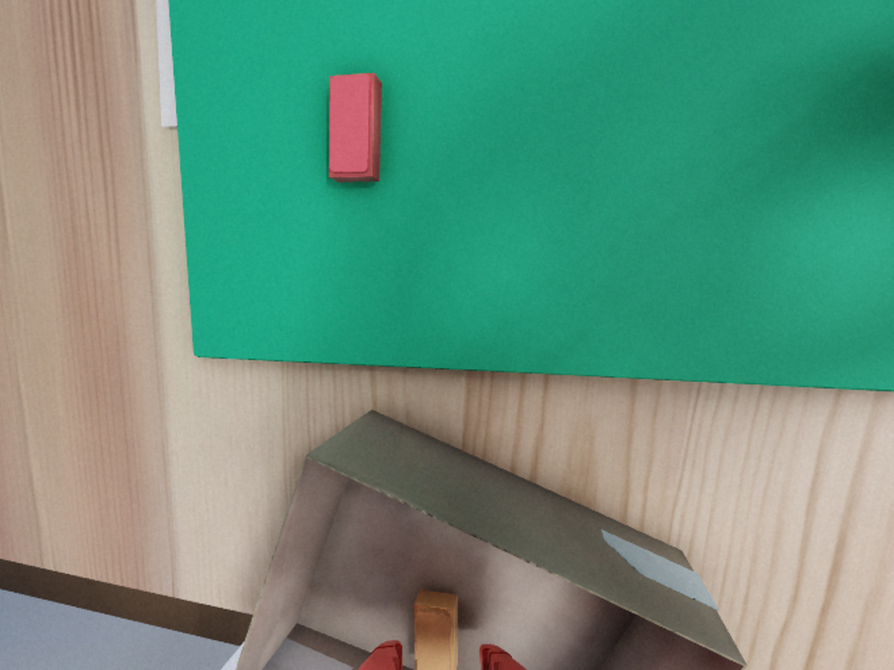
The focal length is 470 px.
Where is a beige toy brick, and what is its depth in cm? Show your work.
Location: (440, 650)
Edges: (414, 636), (457, 636)
Size in pixels = 457 - 414 = 43 px
Physical size: about 1.7 cm
Depth = focal length * physical size / size in pixels = 470 * 1.7 / 43 = 18.6 cm
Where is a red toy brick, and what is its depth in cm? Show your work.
Location: (347, 106)
Edges: (329, 127), (380, 127)
Size in pixels = 380 - 329 = 51 px
Physical size: about 1.7 cm
Depth = focal length * physical size / size in pixels = 470 * 1.7 / 51 = 15.7 cm
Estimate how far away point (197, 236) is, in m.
0.185
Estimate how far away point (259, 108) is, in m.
0.170
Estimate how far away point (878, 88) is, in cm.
12.8
